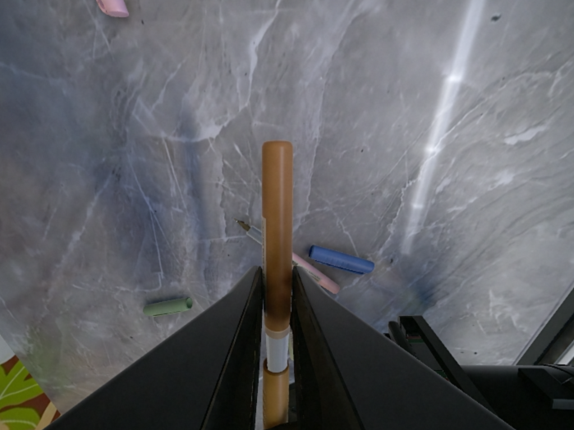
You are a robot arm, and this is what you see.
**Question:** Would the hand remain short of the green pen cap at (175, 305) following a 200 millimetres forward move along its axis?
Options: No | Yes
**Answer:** No

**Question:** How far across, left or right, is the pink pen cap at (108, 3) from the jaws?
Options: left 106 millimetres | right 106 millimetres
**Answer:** left 106 millimetres

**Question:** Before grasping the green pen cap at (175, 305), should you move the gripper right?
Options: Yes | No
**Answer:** No

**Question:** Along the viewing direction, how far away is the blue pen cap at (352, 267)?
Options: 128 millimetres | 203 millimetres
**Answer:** 203 millimetres

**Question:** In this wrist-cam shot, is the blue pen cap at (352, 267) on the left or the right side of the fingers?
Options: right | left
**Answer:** right

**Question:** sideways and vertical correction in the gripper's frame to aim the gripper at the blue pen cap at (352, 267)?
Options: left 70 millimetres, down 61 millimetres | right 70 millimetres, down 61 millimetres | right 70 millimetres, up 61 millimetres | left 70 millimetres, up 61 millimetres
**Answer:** right 70 millimetres, down 61 millimetres

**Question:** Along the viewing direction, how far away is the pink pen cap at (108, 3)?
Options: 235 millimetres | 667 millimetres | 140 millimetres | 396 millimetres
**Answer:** 140 millimetres

